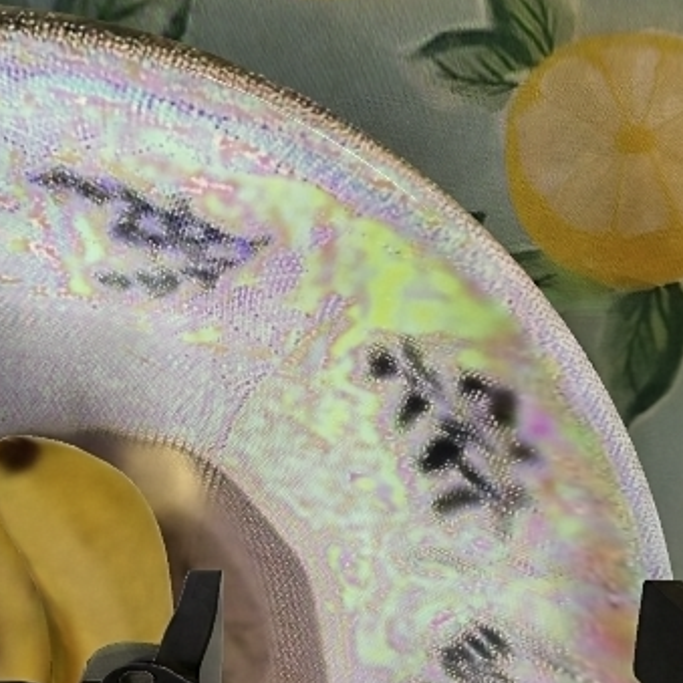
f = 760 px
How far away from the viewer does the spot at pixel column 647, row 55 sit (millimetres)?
I'd estimate 236 mm.
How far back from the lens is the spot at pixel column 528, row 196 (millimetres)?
It's 239 mm away.
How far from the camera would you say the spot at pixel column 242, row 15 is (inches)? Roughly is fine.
Looks like 9 in.
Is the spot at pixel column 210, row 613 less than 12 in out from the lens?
yes
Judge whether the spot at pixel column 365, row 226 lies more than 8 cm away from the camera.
yes
